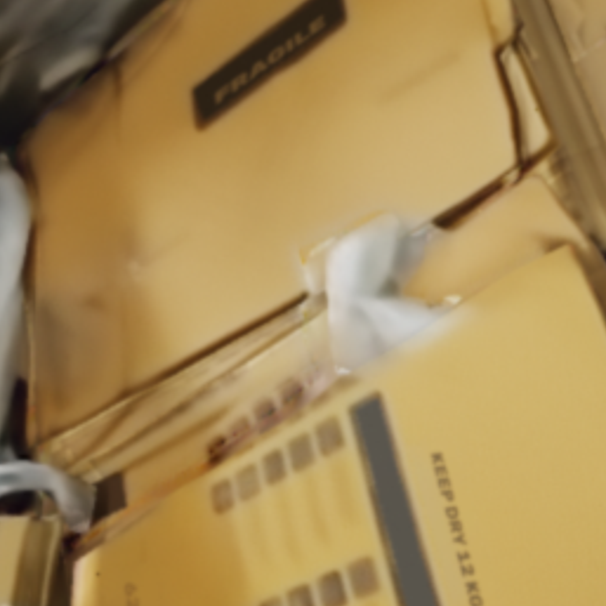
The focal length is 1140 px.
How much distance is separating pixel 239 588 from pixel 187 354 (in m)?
0.250

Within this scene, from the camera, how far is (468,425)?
37.33 inches

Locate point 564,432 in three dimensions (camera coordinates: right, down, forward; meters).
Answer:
(0.194, 0.094, 0.892)

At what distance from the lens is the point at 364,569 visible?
1.009 m

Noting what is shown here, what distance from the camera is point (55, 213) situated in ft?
4.988

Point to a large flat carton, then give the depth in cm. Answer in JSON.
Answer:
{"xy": [397, 86], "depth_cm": 109.1}

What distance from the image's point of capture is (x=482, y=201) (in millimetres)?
1003

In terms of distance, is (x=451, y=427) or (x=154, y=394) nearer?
(x=451, y=427)

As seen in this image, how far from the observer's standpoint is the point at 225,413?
1207mm

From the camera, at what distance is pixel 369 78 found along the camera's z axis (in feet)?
3.683

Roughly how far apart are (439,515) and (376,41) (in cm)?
46.2

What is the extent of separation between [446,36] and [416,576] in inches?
18.76

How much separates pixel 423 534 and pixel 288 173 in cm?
39.6

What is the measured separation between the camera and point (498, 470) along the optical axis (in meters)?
0.927

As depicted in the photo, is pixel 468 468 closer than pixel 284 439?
Yes

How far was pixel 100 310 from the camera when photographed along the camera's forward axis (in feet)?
4.516

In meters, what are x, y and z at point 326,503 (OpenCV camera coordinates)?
(0.019, 0.174, 1.041)

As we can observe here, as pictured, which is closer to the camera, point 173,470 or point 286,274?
point 286,274
